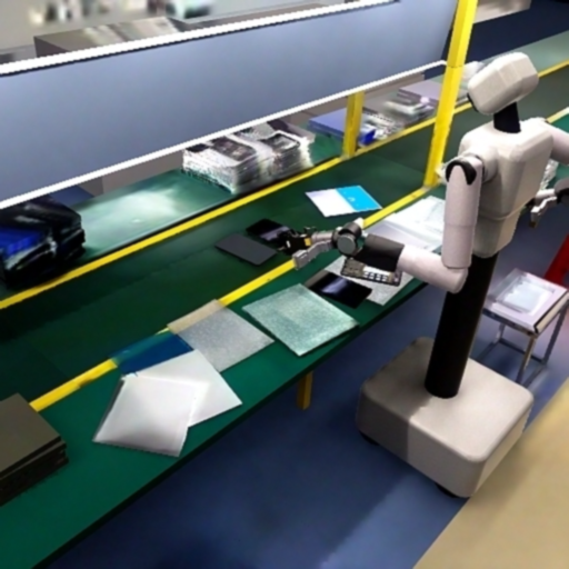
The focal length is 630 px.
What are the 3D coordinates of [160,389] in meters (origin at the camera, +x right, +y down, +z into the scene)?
(-0.310, 0.263, 1.566)

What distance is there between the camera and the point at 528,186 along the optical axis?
1811 millimetres

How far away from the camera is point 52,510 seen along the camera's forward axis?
127.6cm

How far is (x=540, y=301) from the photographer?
2610mm

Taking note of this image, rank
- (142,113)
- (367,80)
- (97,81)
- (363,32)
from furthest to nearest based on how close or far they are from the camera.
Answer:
(367,80)
(363,32)
(142,113)
(97,81)

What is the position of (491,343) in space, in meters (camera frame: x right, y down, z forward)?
(0.984, 0.282, 2.974)

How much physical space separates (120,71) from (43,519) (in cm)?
93.4

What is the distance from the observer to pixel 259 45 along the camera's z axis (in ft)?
5.214

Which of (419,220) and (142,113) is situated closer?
(142,113)

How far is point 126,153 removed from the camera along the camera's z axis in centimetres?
145.1

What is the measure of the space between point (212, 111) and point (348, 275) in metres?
0.713

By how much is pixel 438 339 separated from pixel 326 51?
1049 millimetres

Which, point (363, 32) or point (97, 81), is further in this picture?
point (363, 32)

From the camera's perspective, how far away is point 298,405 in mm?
2589

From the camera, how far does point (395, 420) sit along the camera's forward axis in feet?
7.427

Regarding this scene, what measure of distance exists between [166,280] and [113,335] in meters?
0.296

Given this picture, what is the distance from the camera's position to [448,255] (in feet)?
5.748
